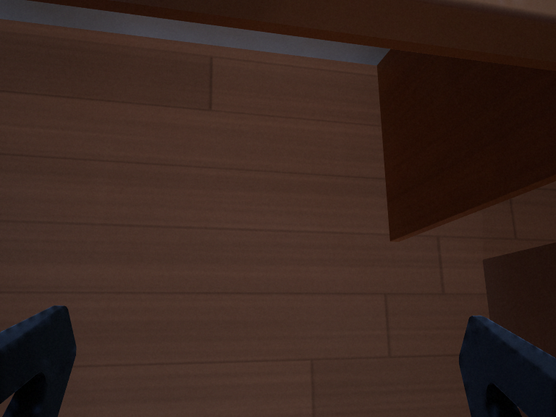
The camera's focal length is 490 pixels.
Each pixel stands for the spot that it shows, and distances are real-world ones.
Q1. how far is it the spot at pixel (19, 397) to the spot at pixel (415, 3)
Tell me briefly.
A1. Approximately 238 mm.

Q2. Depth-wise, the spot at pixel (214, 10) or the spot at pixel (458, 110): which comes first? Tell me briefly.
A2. The spot at pixel (214, 10), it seems.

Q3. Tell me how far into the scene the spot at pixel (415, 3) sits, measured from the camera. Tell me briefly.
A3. Looks like 248 mm.

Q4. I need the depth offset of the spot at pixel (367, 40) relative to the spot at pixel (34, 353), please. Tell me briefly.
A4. I'd say 244 mm.

